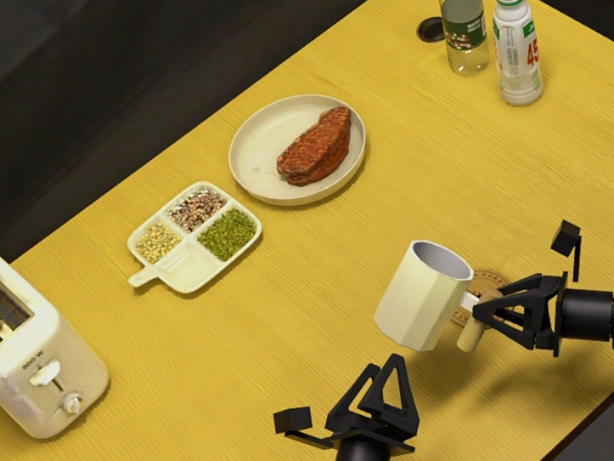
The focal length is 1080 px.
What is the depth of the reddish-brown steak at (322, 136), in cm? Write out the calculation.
Actual span: about 14.4 cm
Edge pixels: (284, 175), (349, 110)
Apparent span = sqrt((349 - 284)^2 + (175 - 110)^2) = 92 px
Distance from the camera = focal length * actual span / apparent span = 1080 * 14.4 / 92 = 169.0 cm
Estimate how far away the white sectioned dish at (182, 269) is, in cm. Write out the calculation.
Actual span: about 19.7 cm
Edge pixels: (134, 286), (237, 201)
Apparent span = sqrt((237 - 134)^2 + (286 - 201)^2) = 134 px
Distance from the camera = focal length * actual span / apparent span = 1080 * 19.7 / 134 = 158.8 cm
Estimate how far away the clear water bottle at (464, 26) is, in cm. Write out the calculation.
Actual span: about 6.2 cm
Edge pixels: (444, 29), (485, 24)
Apparent span = sqrt((485 - 444)^2 + (29 - 24)^2) = 41 px
Distance from the camera = focal length * actual span / apparent span = 1080 * 6.2 / 41 = 163.3 cm
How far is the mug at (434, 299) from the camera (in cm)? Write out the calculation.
Actual span: about 12.7 cm
Edge pixels: (401, 346), (463, 259)
Apparent span = sqrt((463 - 401)^2 + (346 - 259)^2) = 107 px
Distance from the camera = focal length * actual span / apparent span = 1080 * 12.7 / 107 = 128.2 cm
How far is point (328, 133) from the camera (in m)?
1.61
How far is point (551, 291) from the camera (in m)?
1.20
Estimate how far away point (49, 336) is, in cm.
132.6
